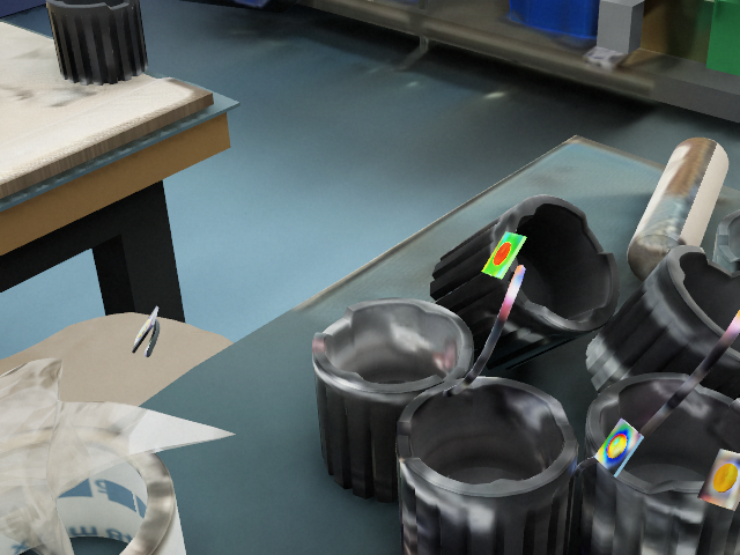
Input: Tell me how far into the scene the spot at (461,302) sits, measured from the camera. Reply in plain English.
Output: Close to 1.5 ft.
Input: Using depth, how far is the clear bag near (47,458) from the spot at (216,320)? Reply in plain English.
Output: Roughly 4.9 ft in a straight line.
Input: How much distance separates the camera from the clear bag near (47,458)? Reply in plain English.
Output: That's 1.0 ft.
Input: Which of the shiny cylinder near (679,226) and the spot at (475,450) is the camera farther from? Reply in plain English.
Output: It's the shiny cylinder near (679,226).
